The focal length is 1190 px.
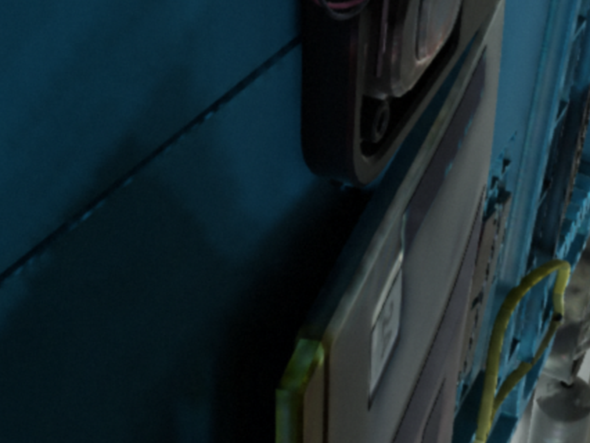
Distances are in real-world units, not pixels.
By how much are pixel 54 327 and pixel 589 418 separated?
13.58 inches

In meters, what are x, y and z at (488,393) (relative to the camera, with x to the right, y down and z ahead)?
(0.040, 0.035, 0.252)

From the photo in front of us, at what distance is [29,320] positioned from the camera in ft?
0.257

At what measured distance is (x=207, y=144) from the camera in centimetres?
9.7

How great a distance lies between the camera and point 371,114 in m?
0.118

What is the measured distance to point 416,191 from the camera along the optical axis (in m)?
0.134

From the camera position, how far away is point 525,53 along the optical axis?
0.703 ft

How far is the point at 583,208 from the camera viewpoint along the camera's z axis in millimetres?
299

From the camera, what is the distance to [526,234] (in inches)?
9.76

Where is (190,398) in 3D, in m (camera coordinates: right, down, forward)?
(-0.010, 0.016, 0.110)

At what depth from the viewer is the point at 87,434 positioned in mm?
92
